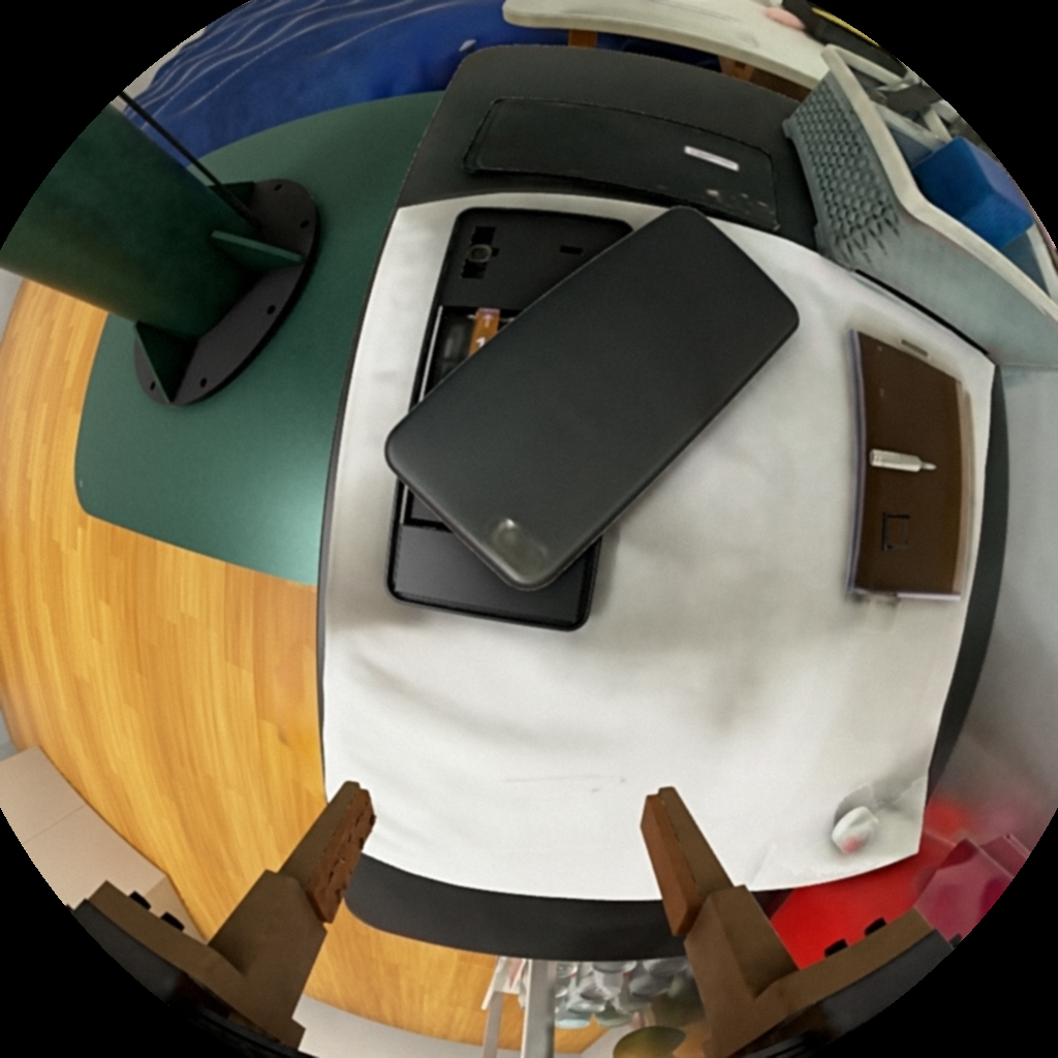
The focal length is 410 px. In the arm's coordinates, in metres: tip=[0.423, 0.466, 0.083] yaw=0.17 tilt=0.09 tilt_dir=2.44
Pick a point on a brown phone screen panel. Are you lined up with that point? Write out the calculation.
Brown phone screen panel: at (936, 499)
Spot straight below the gripper: (528, 679)
Gap right in the image ≈ 0.225 m
Gap up in the image ≈ 0.083 m
Image right, in the arm's axes = (cos(yaw), sin(yaw)) = (cos(0.17), sin(0.17)) = (0.986, 0.169)
Image up, in the arm's axes = (-sin(yaw), cos(yaw)) = (-0.169, 0.986)
Move = gap right × image right + gap up × image up = 0.225 × (0.986, 0.169) + 0.083 × (-0.169, 0.986) = (0.208, 0.120) m
Goal = tip + move = (0.423, 0.466) + (0.208, 0.120) = (0.631, 0.586) m
Length of the move = √(0.208² + 0.120²) = 0.240 m
Lined up (within 0.02 m)? 0.240 ≥ 0.02, so no
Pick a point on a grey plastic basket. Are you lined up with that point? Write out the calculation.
Grey plastic basket: at (849, 190)
Spot straight below the gripper: (528, 679)
Gap right in the image ≈ 0.171 m
Gap up in the image ≈ 0.247 m
Image right, in the arm's axes = (cos(yaw), sin(yaw)) = (cos(0.17), sin(0.17)) = (0.986, 0.169)
Image up, in the arm's axes = (-sin(yaw), cos(yaw)) = (-0.169, 0.986)
Move = gap right × image right + gap up × image up = 0.171 × (0.986, 0.169) + 0.247 × (-0.169, 0.986) = (0.127, 0.272) m
Goal = tip + move = (0.423, 0.466) + (0.127, 0.272) = (0.550, 0.738) m
Length of the move = √(0.127² + 0.272²) = 0.300 m
Lined up (within 0.02 m)? 0.300 ≥ 0.02, so no
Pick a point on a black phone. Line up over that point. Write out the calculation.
Black phone: at (496, 424)
Spot straight below the gripper: (528, 679)
Gap right in the image ≈ -0.010 m
Gap up in the image ≈ 0.102 m
Image right, in the arm's axes = (cos(yaw), sin(yaw)) = (cos(0.17), sin(0.17)) = (0.986, 0.169)
Image up, in the arm's axes = (-sin(yaw), cos(yaw)) = (-0.169, 0.986)
Move = gap right × image right + gap up × image up = -0.010 × (0.986, 0.169) + 0.102 × (-0.169, 0.986) = (-0.027, 0.099) m
Goal = tip + move = (0.423, 0.466) + (-0.027, 0.099) = (0.396, 0.565) m
Length of the move = √((-0.027)² + 0.099²) = 0.103 m
Already lined up (within 0.02 m)? 0.103 ≥ 0.02, so no
